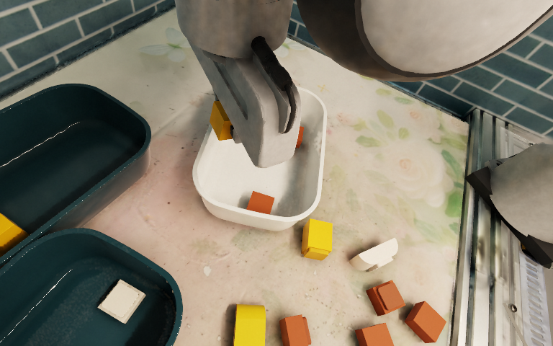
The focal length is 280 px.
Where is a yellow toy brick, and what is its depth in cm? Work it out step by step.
Pixel: (315, 231)
Endpoints: (315, 259), (319, 220)
Span in the image = sqrt((319 - 315)**2 + (259 - 220)**2) = 39 px
True span ~ 5.0 cm
Depth = focal length * true span / span in the image = 280 * 5.0 / 39 = 35.9 cm
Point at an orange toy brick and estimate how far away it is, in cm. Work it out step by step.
Pixel: (391, 296)
Endpoints: (372, 304), (398, 291)
Span in the image = sqrt((398 - 372)**2 + (304 - 291)**2) = 29 px
True span ~ 3.6 cm
Depth = focal length * true span / span in the image = 280 * 3.6 / 29 = 34.8 cm
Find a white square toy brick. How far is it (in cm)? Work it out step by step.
Pixel: (121, 308)
Endpoints: (109, 292), (135, 310)
Span in the image = sqrt((135 - 109)**2 + (310 - 292)**2) = 32 px
True span ~ 3.3 cm
Depth = focal length * true span / span in the image = 280 * 3.3 / 32 = 28.9 cm
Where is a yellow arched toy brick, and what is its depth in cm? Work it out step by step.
Pixel: (248, 331)
Endpoints: (234, 324), (265, 326)
Span in the image = sqrt((265 - 234)**2 + (326 - 324)**2) = 31 px
True span ~ 3.3 cm
Depth = focal length * true span / span in the image = 280 * 3.3 / 31 = 29.8 cm
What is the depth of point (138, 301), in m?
0.296
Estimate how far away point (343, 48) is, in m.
0.112
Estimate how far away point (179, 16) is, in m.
0.201
